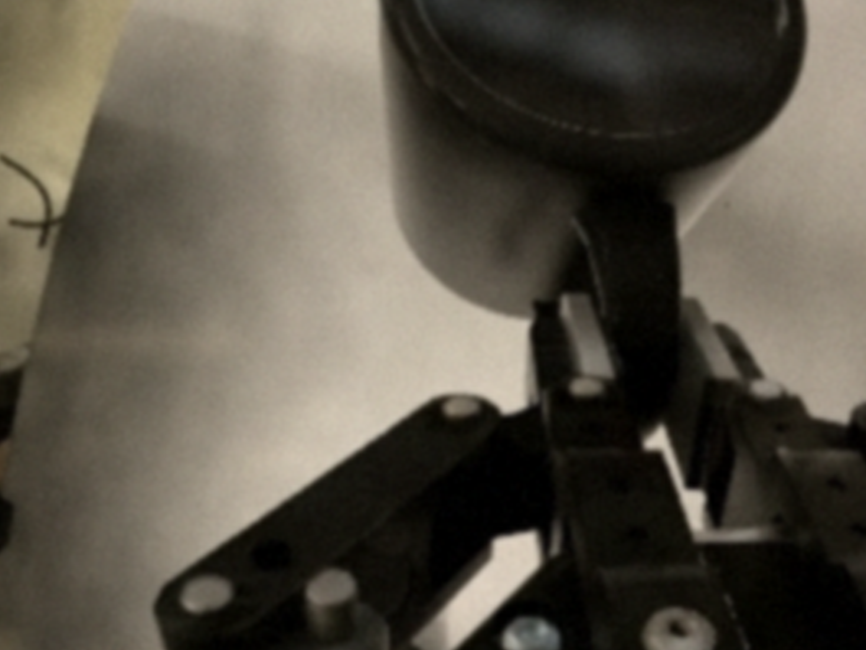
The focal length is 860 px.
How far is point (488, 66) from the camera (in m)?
0.145
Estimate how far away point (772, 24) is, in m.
0.152
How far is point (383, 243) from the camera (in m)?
0.292
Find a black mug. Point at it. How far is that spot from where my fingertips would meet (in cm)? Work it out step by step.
Where the fingertips would meet: pixel (622, 343), depth ≈ 17.2 cm
Black mug: pixel (645, 37), depth ≈ 14.9 cm
Ahead = object depth - fingertip depth = 14.9 - 17.2 = -2.3 cm
Right of the fingertips ≈ 0.1 cm
Down from the fingertips ≈ -5.6 cm
Straight-line distance = √(ahead² + right² + down²) = √((-2.3)² + 0.1² + (-5.6)²) = 6.1 cm
